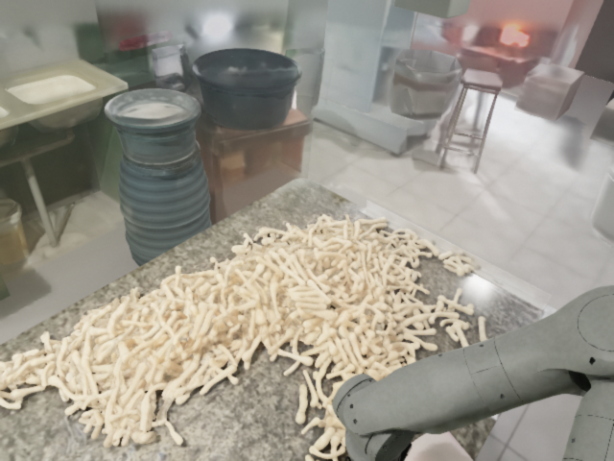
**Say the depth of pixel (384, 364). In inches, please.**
41.0 inches

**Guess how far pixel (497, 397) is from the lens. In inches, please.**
21.5 inches

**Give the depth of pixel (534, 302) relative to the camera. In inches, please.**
49.8 inches

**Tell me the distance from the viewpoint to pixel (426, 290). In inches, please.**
49.3 inches

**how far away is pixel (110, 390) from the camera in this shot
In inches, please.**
37.2 inches

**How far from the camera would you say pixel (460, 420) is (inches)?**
22.2 inches

